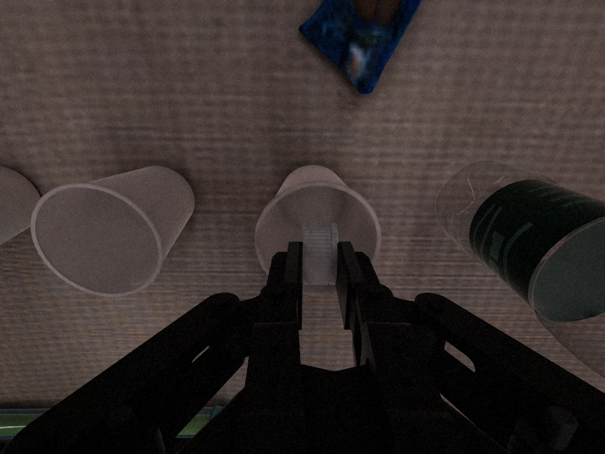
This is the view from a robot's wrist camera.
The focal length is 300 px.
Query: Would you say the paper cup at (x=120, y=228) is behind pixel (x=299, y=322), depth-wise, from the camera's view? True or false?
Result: true
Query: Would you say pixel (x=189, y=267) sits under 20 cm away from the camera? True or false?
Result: false
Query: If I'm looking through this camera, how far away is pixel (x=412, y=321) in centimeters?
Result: around 9.5 cm
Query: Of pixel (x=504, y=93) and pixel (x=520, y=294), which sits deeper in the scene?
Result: pixel (x=504, y=93)
